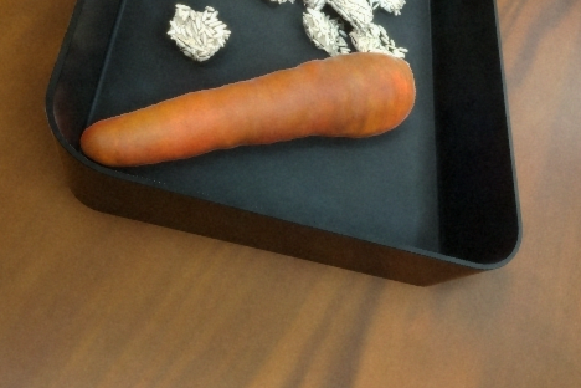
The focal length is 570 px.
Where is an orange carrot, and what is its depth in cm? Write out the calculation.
Position in the image: (374, 105)
Opposite edges: (87, 129), (414, 88)
Span in pixels = √((414 - 87)² + (129 - 88)²) = 330 px
Real span ≈ 14.1 cm
Distance from the camera = focal length · real span / span in pixels = 570 · 14.1 / 330 = 24.4 cm
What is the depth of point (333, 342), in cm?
23.3
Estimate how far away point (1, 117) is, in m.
0.218
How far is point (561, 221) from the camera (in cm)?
31.4
